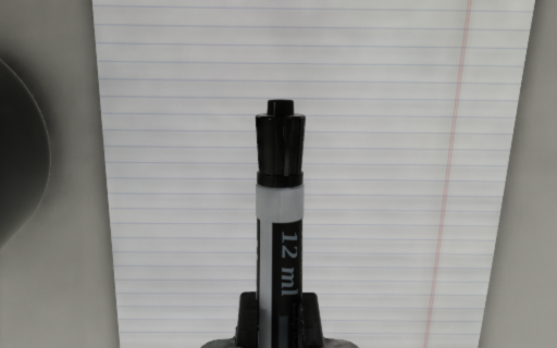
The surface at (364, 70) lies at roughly 25.0 centimeters from the camera.
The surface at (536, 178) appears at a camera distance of 27.7 centimeters.
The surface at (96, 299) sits 29.4 centimeters from the camera.
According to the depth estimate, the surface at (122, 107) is 25.3 centimeters from the camera.
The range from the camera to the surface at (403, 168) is 26.6 centimeters.
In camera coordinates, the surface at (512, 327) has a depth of 30.6 centimeters.
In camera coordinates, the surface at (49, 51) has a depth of 25.1 centimeters.
